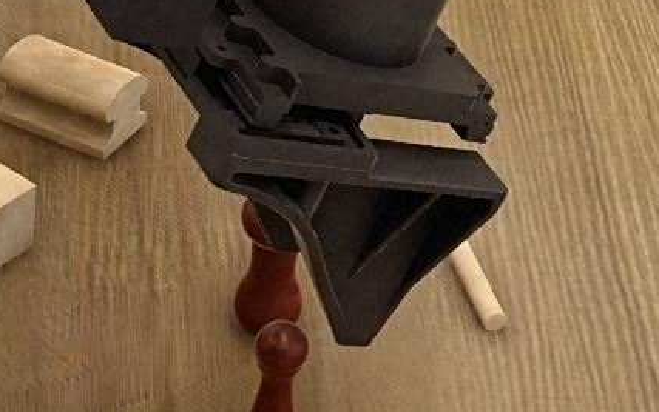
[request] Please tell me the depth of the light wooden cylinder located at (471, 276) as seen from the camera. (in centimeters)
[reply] 93.9 cm
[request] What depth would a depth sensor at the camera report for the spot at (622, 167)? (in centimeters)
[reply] 102.0 cm
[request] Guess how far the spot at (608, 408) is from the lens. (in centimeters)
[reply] 90.2 cm
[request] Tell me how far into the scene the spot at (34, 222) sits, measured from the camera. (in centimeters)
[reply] 94.8 cm
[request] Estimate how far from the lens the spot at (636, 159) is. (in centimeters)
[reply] 102.6 cm
